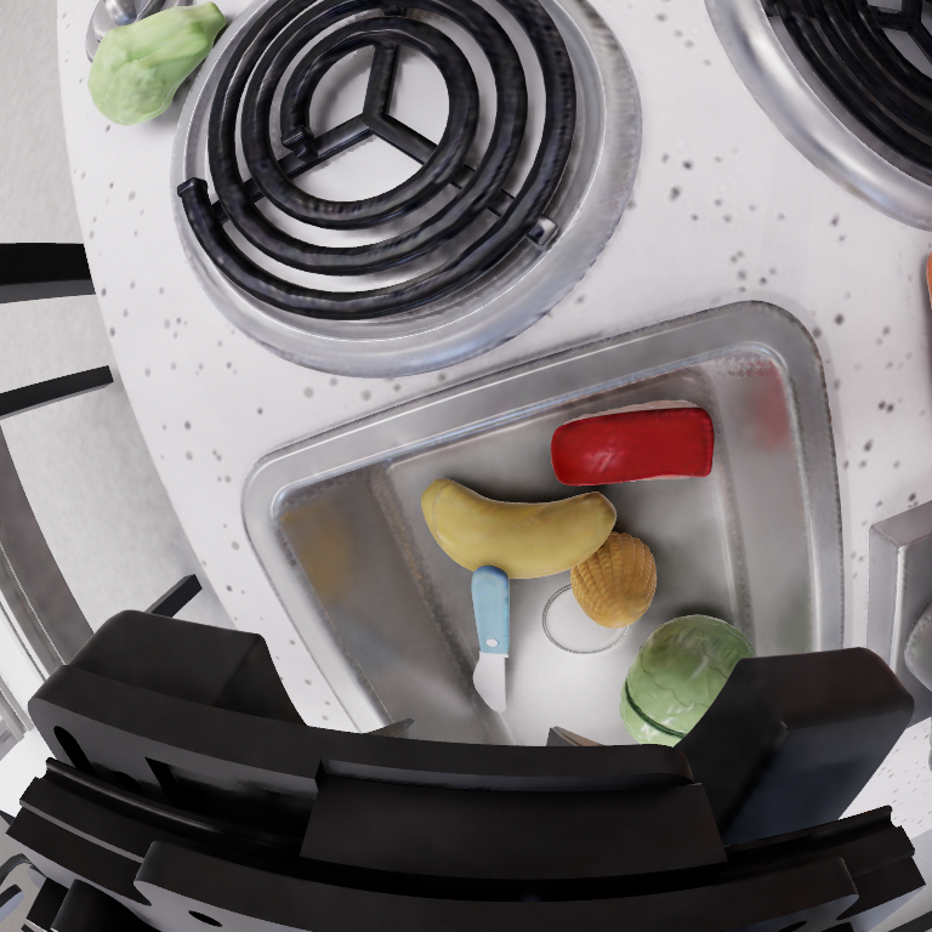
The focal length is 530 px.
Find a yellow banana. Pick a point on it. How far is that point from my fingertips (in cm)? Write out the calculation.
Where the fingertips would meet: pixel (482, 734), depth ~ 14.4 cm
Yellow banana: pixel (513, 539), depth ~ 19.2 cm
Forward = object depth - fingertip depth = 19.2 - 14.4 = 4.8 cm
Right of the fingertips ~ 1.0 cm
Down from the fingertips ~ -5.4 cm
Total distance = sqrt(forward**2 + right**2 + down**2) = sqrt(4.8**2 + 1.0**2 + (-5.4)**2) = 7.3 cm
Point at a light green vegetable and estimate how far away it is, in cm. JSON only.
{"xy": [124, 74], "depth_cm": 8.8}
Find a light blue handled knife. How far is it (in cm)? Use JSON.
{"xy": [493, 664], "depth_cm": 22.7}
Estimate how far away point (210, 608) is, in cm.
92.0
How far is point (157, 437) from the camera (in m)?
0.151
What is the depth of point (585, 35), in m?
0.098
